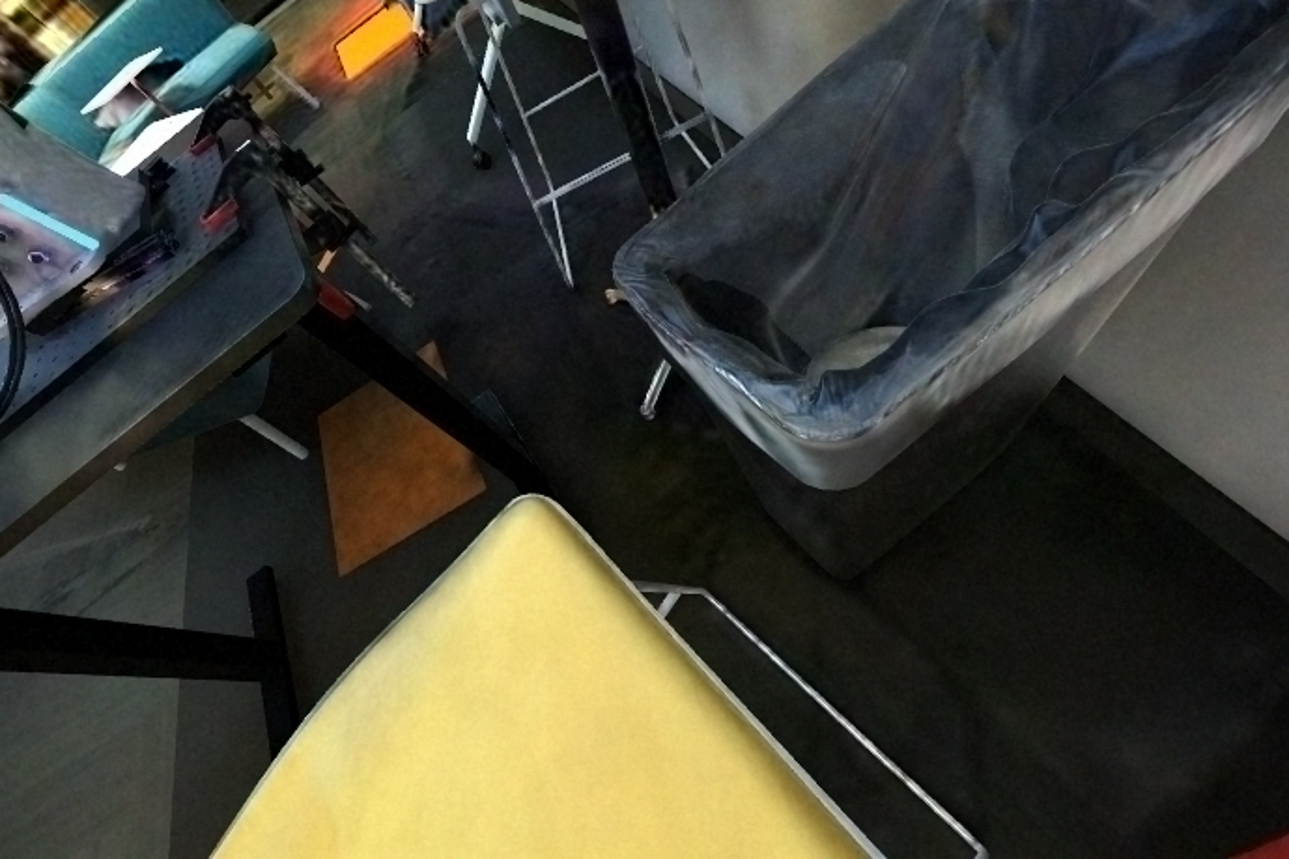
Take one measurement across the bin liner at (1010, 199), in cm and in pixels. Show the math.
True size ≈ 30.1 cm
Endpoints: (866, 32), (1090, 293)
Size in pixels = √((1090 − 866)² + (293 − 32)²) = 344 px
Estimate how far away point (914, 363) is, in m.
0.34
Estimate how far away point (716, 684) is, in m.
0.29
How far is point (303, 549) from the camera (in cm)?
152.4
